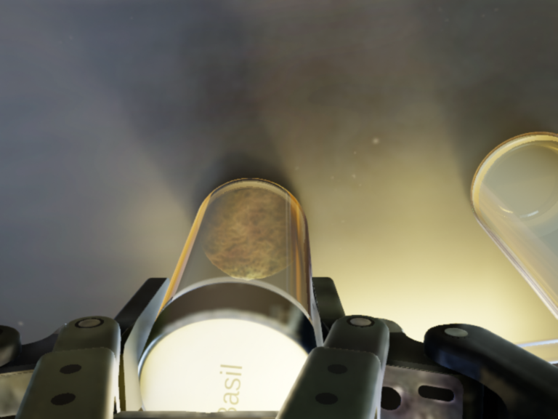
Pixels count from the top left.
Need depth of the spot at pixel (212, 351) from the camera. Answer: 11.4 centimeters.
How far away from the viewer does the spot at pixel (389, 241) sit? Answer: 20.6 centimeters or so.
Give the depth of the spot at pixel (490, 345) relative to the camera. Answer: That's 9.5 centimeters.
